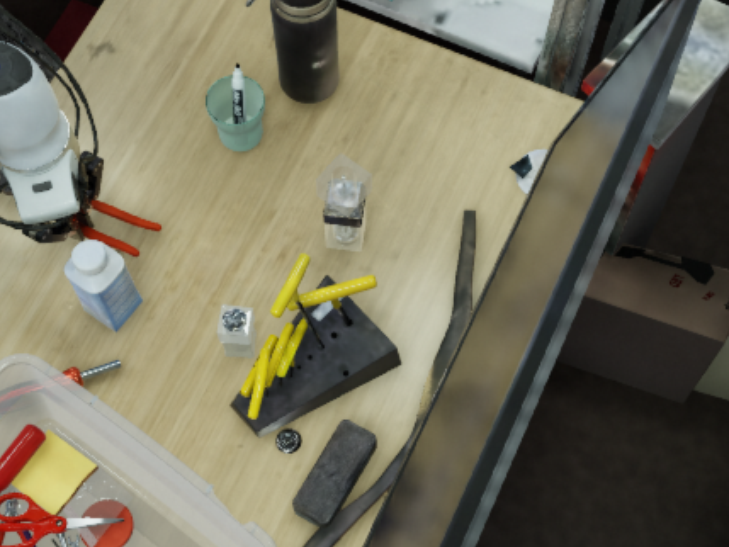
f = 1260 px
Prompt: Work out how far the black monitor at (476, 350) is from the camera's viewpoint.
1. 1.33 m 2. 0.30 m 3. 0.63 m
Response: 1.

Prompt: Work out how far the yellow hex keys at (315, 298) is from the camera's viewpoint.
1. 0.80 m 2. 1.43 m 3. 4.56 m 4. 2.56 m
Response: 2.

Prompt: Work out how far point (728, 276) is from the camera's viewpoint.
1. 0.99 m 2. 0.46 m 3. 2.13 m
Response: 3.

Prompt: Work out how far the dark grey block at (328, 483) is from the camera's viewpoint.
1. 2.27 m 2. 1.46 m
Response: 2.

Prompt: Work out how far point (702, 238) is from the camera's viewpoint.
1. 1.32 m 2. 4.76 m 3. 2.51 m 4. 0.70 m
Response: 3.

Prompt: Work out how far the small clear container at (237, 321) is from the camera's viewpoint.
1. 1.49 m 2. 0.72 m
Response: 1.

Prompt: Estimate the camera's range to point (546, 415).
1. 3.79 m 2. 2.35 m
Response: 2.

